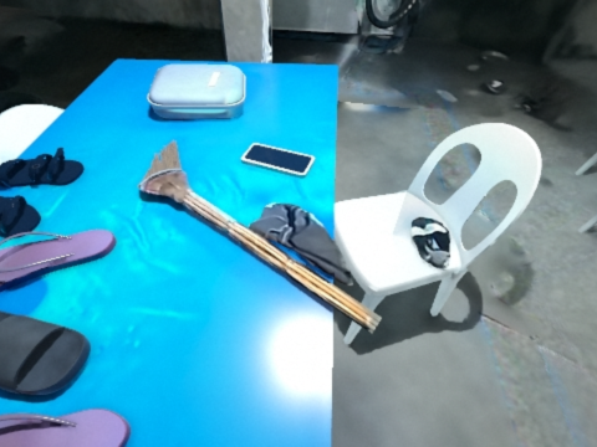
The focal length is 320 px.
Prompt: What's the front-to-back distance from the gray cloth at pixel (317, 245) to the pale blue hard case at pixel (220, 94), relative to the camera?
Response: The pale blue hard case at pixel (220, 94) sits 25.5 cm further back.

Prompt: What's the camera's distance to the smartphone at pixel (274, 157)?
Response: It's 82.0 cm away.

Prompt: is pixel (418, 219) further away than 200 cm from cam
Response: nope

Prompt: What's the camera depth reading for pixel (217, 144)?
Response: About 86.0 cm from the camera.

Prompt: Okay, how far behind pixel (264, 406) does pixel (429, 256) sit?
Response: Pixel (429, 256) is 58.4 cm farther back.

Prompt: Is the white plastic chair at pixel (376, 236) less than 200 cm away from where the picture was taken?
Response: yep

